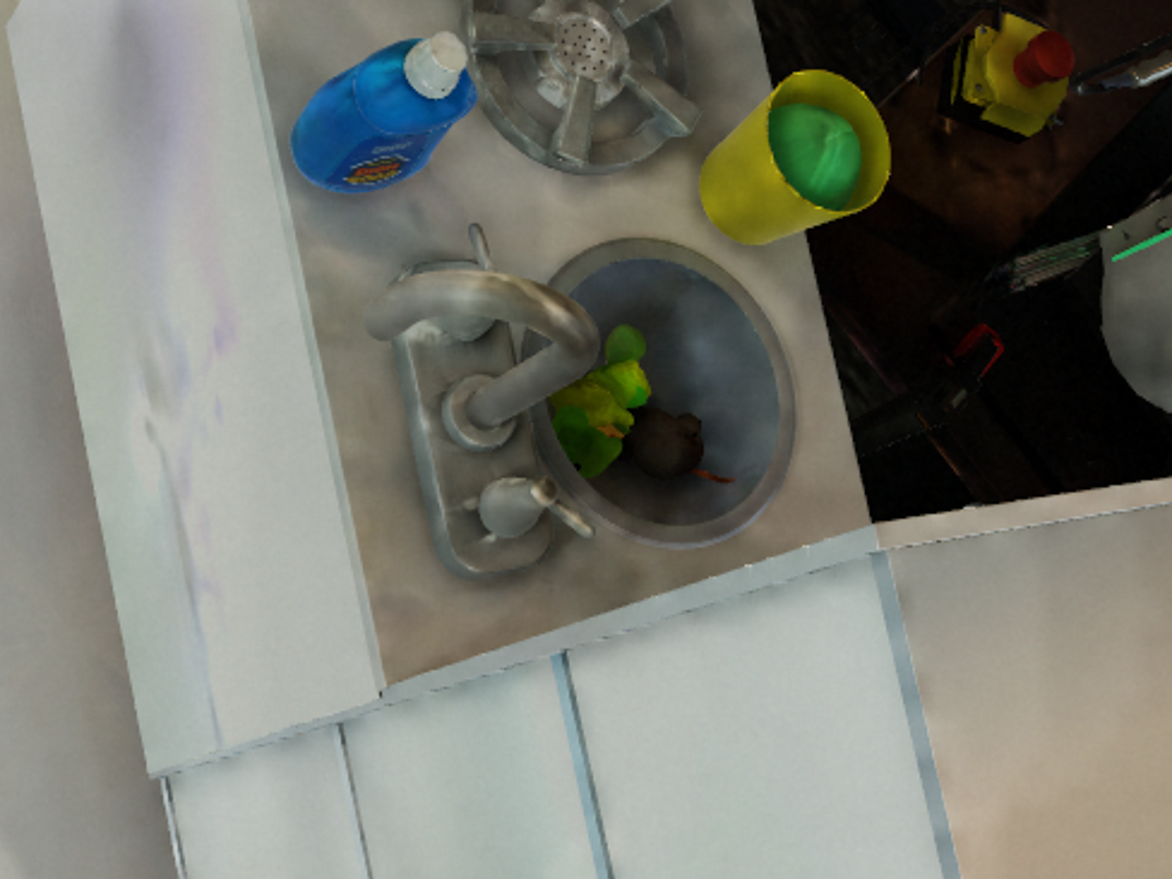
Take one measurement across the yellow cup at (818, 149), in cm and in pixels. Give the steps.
True size ≈ 10.0 cm
Edge pixels: (730, 238), (869, 99)
Apparent size = √((869 − 730)² + (238 − 99)²) = 197 px
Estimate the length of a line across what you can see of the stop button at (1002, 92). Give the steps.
True size ≈ 9.2 cm
Edge pixels: (995, 136), (1016, 17)
Apparent size = √((1016 − 995)² + (136 − 17)²) = 121 px
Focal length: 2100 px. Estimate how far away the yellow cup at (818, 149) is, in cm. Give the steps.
Distance = focal length × true size / apparent size = 2100 × 10.0 / 197 = 106.6 cm
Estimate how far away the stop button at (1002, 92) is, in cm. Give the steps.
Distance = focal length × true size / apparent size = 2100 × 9.2 / 121 = 159.7 cm
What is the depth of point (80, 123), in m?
1.28
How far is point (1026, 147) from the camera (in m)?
1.69
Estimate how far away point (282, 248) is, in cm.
103.4
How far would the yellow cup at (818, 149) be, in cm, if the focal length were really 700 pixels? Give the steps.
Distance = focal length × true size / apparent size = 700 × 10.0 / 197 = 35.5 cm
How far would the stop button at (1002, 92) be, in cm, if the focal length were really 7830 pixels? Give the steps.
Distance = focal length × true size / apparent size = 7830 × 9.2 / 121 = 595.3 cm
